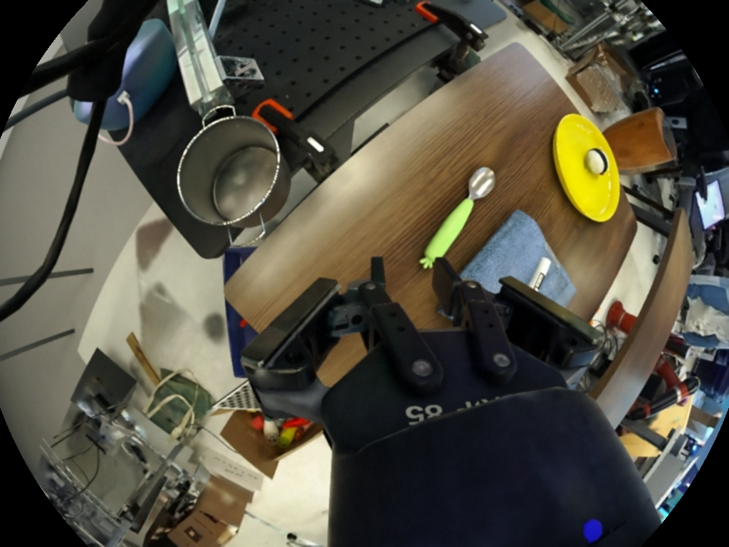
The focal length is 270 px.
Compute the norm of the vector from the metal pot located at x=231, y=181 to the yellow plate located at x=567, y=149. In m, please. About 0.481 metres.
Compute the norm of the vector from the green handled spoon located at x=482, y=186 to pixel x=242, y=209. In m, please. About 0.282 metres.
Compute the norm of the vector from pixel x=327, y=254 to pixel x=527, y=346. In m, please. About 0.230 metres.
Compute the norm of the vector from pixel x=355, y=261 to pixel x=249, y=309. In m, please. About 0.137 metres.
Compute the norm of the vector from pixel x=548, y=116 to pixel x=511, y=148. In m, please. About 0.122 metres.
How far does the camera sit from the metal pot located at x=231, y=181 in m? About 0.246 metres.
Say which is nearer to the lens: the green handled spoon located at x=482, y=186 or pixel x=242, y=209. Pixel x=242, y=209.
